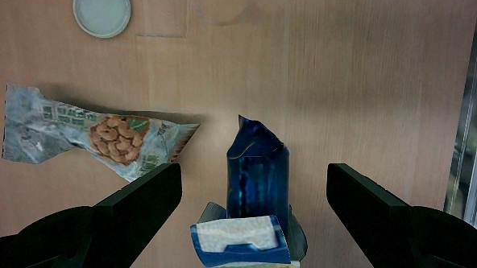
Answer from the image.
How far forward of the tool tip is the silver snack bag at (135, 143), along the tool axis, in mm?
102 mm.
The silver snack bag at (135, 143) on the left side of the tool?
Yep.
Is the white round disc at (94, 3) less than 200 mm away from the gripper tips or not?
Nope.
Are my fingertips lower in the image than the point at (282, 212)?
Nope.
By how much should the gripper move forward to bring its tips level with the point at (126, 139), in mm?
105 mm.
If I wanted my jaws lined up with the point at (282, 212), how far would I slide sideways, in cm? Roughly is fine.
2 cm right.
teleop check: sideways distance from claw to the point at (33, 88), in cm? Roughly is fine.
27 cm left.
